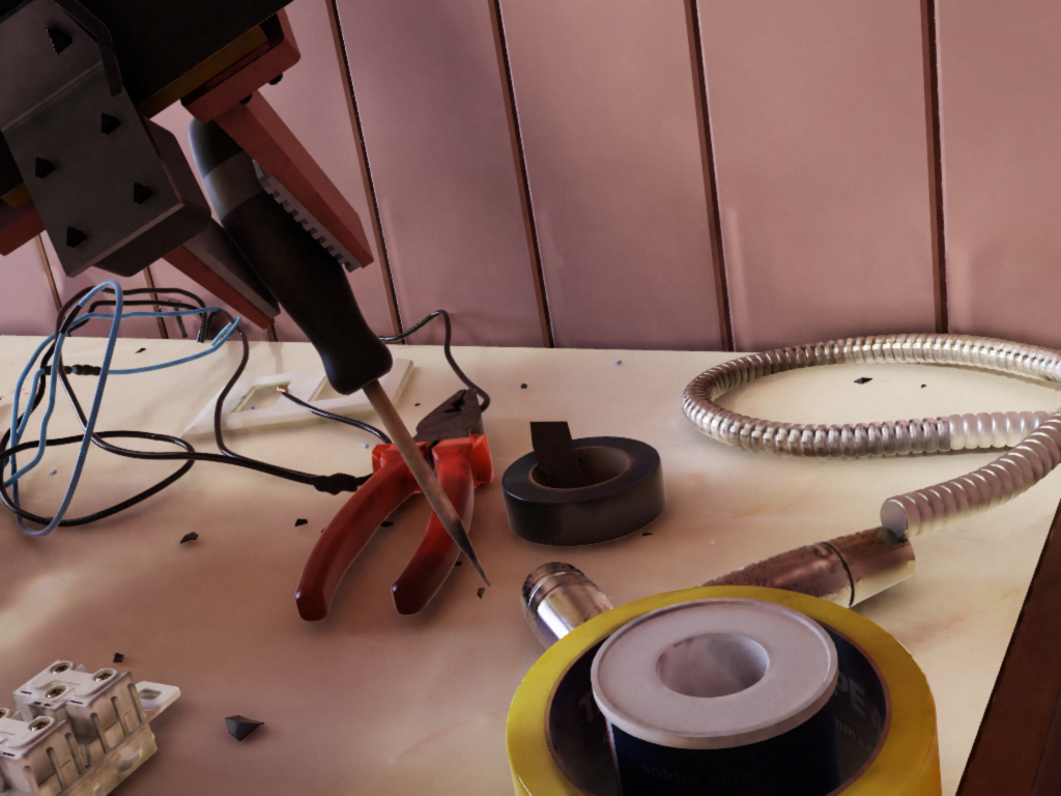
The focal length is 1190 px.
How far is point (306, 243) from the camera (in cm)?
30.7
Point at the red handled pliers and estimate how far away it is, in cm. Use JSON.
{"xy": [348, 544], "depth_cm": 46.6}
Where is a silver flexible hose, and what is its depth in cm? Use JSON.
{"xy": [993, 486], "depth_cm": 39.5}
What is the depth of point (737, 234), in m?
0.618
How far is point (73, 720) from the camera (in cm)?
35.9
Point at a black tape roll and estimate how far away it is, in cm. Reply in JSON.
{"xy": [614, 485], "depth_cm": 46.0}
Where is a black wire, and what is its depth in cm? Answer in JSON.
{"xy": [74, 523], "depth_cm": 56.5}
